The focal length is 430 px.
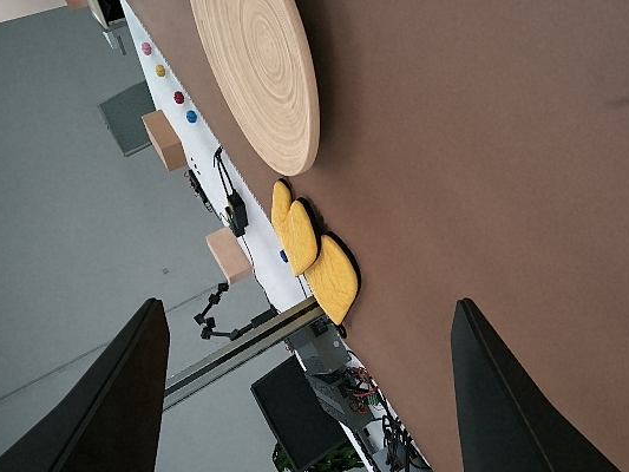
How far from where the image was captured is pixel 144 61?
4.875ft

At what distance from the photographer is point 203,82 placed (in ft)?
2.902

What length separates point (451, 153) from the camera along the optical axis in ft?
1.093

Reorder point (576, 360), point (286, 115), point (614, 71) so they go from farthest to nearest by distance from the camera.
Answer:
point (286, 115) > point (576, 360) > point (614, 71)

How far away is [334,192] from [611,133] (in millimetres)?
368

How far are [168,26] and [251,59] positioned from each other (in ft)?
1.605

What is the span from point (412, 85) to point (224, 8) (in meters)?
0.329

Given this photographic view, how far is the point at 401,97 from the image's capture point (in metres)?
0.355

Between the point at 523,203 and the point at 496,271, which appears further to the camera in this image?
the point at 496,271

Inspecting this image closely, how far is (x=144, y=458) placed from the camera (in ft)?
0.282

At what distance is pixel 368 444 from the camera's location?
107.5 cm

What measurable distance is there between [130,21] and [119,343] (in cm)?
156.4

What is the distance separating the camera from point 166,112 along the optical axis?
1.572 m

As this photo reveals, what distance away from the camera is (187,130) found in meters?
1.378

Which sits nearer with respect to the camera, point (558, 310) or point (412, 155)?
point (558, 310)

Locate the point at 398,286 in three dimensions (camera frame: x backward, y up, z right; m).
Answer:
(-0.526, -0.062, 0.104)

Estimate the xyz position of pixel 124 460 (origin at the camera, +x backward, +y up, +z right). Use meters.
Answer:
(-0.078, -0.041, -0.034)
